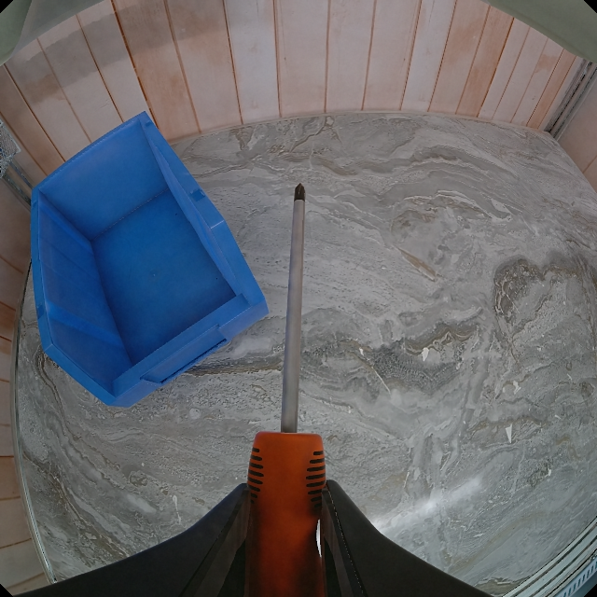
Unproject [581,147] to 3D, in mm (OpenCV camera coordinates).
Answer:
(702, -374, 378)

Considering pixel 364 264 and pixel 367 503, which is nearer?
pixel 367 503

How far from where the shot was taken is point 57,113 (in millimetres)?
258

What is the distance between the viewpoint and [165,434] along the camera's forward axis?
217mm

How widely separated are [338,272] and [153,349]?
0.19 m

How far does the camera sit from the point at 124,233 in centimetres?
29.3

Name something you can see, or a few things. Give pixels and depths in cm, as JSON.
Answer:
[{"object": "blue bin", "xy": [137, 285], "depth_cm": 26.7}]

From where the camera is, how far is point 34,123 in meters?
0.25

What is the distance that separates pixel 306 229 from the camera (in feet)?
0.96

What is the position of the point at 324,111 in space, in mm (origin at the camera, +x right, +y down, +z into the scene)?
(44, -320, 413)

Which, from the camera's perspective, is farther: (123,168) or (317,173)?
(317,173)

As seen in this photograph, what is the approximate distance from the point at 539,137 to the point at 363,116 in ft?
1.51

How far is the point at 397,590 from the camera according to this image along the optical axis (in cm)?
2.1

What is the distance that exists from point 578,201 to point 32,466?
96.1 cm

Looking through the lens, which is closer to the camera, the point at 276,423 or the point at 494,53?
the point at 276,423

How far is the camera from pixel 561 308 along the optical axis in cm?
25.8

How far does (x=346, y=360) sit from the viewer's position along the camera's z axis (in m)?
0.24

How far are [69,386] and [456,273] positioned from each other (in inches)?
17.34
